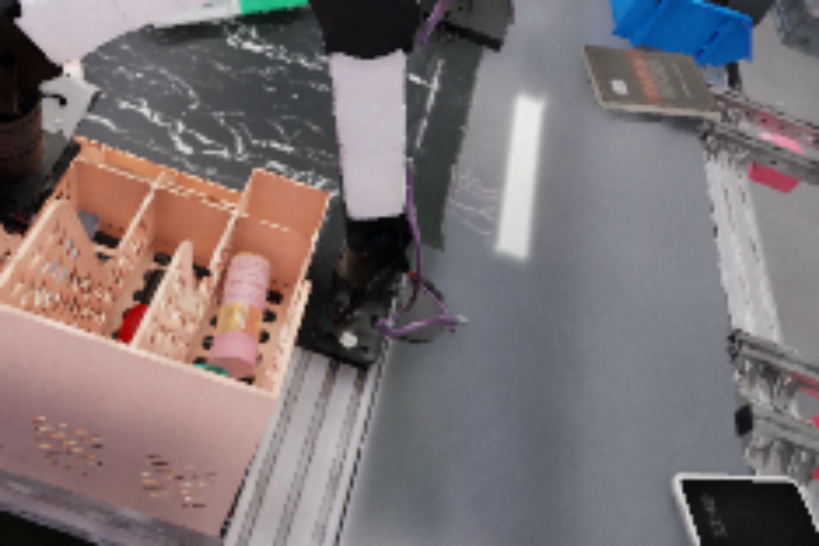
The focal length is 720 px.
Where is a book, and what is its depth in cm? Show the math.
Pixel: (638, 85)
Opposite edges: (588, 76), (709, 87)
Span in the image = sqrt((709 - 588)**2 + (87 - 76)**2) = 121 px
Actual span ~ 20.3 cm
Depth = focal length * actual span / span in the image = 720 * 20.3 / 121 = 120.8 cm
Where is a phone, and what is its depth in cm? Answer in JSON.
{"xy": [785, 533], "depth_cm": 72.4}
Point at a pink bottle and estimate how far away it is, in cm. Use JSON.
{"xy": [239, 288], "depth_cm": 69.4}
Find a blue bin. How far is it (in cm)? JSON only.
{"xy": [680, 33], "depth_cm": 126.8}
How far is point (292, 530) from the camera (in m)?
0.615
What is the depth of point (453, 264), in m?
0.848
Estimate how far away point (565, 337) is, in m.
0.823
